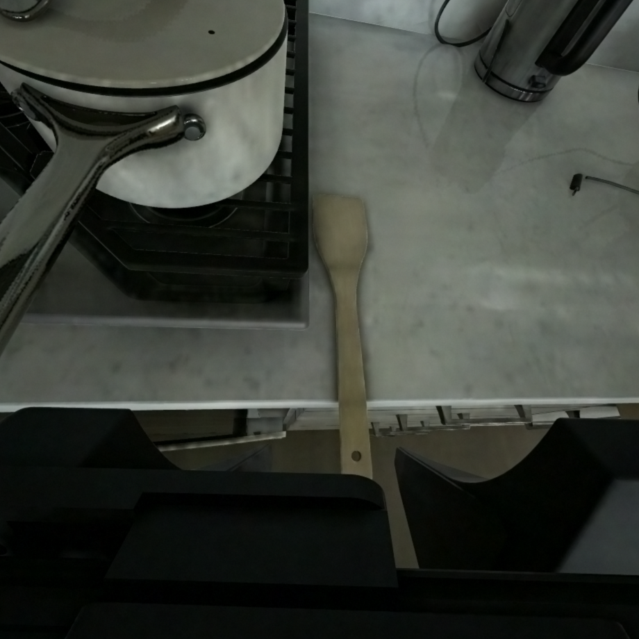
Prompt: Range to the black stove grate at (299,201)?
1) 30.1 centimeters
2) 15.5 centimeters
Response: 1) 30.1 centimeters

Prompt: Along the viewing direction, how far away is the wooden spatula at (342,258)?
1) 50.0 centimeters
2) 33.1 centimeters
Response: 2) 33.1 centimeters

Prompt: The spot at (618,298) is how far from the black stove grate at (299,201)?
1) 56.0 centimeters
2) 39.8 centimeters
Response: 2) 39.8 centimeters

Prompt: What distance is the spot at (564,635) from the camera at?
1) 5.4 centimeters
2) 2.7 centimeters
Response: 2) 2.7 centimeters

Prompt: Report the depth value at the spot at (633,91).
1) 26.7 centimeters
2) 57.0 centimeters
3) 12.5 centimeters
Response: 2) 57.0 centimeters

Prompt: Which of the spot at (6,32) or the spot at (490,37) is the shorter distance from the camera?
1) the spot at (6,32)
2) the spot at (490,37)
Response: 1) the spot at (6,32)

